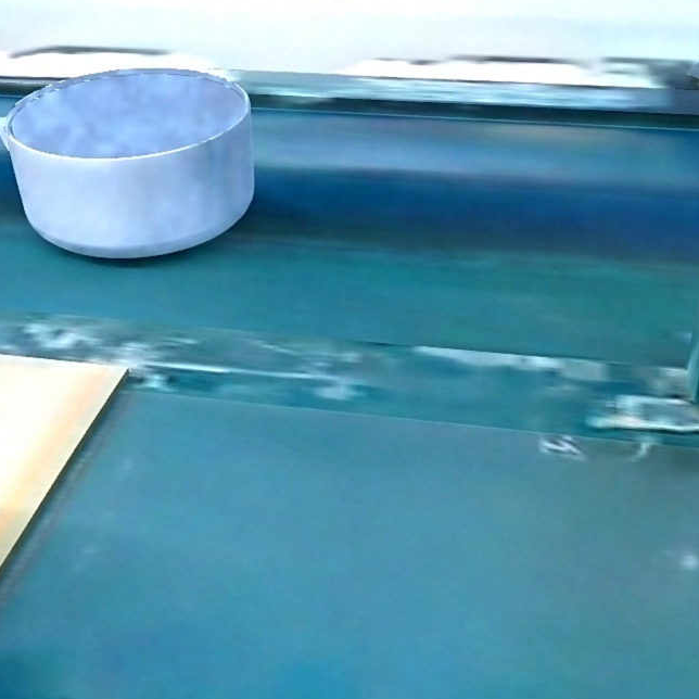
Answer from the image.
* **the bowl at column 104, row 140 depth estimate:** 0.775 metres.
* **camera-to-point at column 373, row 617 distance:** 0.417 metres.
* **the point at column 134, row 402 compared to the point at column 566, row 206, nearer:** The point at column 134, row 402.
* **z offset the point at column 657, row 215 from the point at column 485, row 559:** 0.273 metres.
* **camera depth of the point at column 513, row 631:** 0.410 metres.
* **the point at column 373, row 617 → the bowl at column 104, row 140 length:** 0.499 metres.
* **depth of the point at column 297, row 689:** 0.387 metres.
